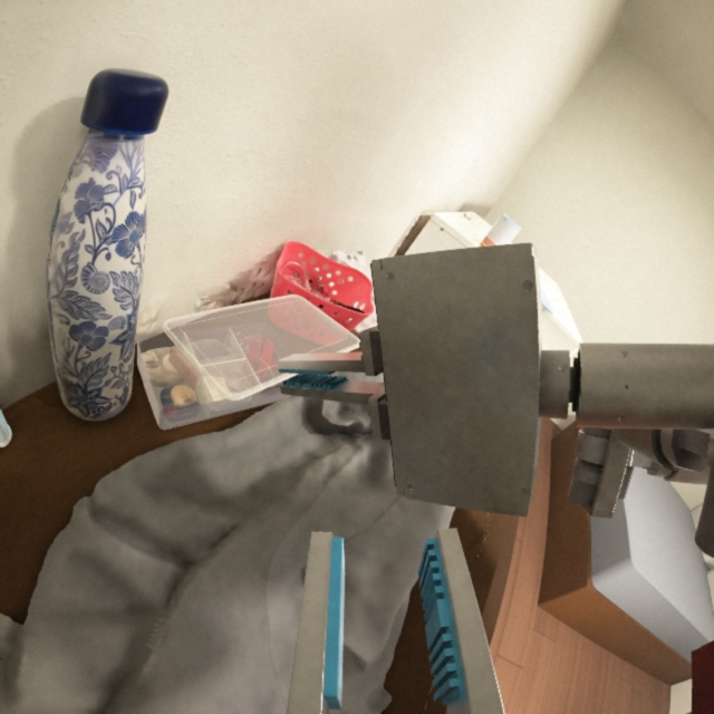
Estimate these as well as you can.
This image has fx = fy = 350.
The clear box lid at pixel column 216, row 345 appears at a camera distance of 24.7 cm.
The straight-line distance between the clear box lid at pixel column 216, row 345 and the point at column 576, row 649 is 203.2 cm.
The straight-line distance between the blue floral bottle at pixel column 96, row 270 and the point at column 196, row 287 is 21.9 cm.
